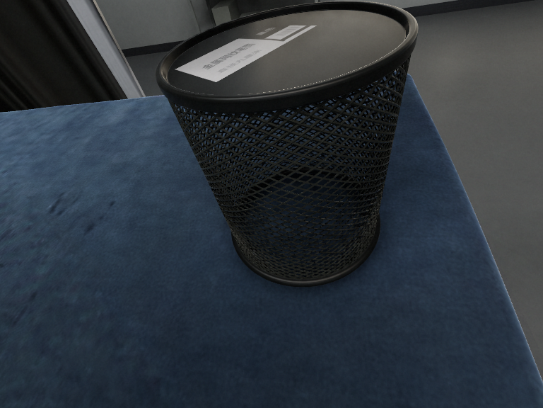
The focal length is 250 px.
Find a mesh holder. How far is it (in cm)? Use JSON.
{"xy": [369, 39], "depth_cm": 7.4}
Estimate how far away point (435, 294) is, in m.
0.114
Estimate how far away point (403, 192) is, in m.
0.155
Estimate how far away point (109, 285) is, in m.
0.144
